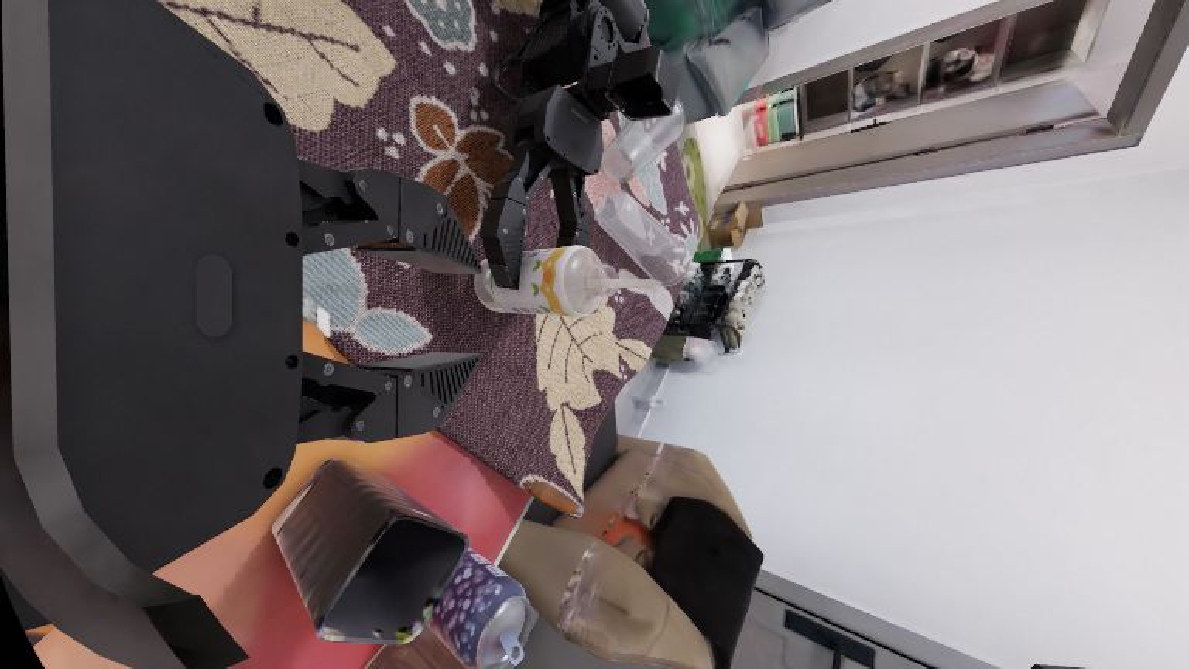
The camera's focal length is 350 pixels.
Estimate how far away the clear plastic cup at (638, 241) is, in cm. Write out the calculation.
Actual span ≈ 6.9 cm
Edges: (627, 253), (659, 221)
Apparent span = √((659 - 627)² + (253 - 221)²) = 45 px
Depth = focal length × actual span / apparent span = 350 × 6.9 / 45 = 53.7 cm
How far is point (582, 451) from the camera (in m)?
0.483
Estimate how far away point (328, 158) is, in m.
0.267
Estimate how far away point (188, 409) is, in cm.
5.4
